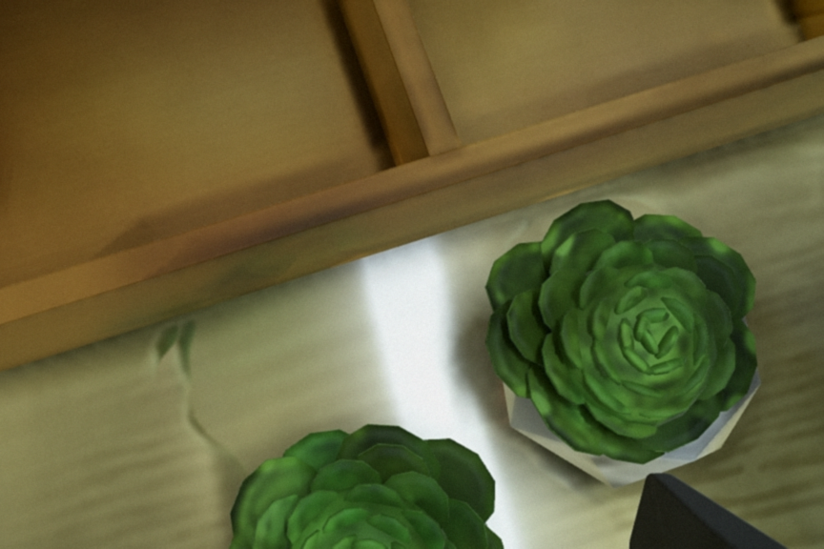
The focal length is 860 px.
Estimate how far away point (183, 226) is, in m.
0.248
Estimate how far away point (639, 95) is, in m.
0.211
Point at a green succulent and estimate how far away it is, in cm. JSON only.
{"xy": [613, 383], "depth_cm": 19.2}
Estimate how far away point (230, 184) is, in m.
0.251
